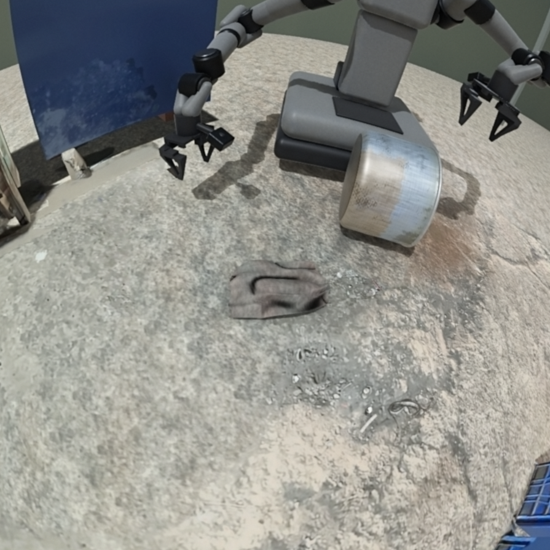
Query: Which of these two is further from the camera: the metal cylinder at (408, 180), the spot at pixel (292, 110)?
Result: the spot at pixel (292, 110)
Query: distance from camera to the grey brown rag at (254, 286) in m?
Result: 0.540 meters
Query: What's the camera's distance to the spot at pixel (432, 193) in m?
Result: 0.495 meters
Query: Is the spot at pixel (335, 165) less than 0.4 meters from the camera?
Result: no
